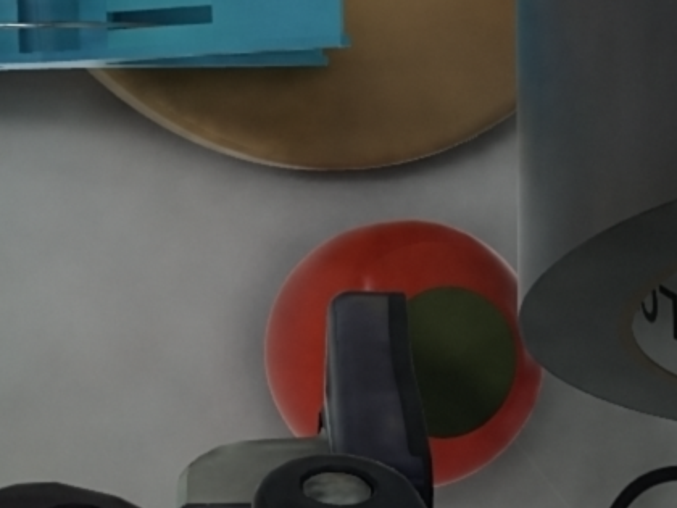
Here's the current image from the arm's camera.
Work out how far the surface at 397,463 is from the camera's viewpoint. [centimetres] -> 13.6
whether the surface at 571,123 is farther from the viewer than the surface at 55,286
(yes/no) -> no
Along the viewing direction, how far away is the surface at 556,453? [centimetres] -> 43.5
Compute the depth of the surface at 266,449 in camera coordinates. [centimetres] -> 14.3
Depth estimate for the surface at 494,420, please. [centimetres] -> 37.5
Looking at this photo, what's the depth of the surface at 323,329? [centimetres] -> 36.3
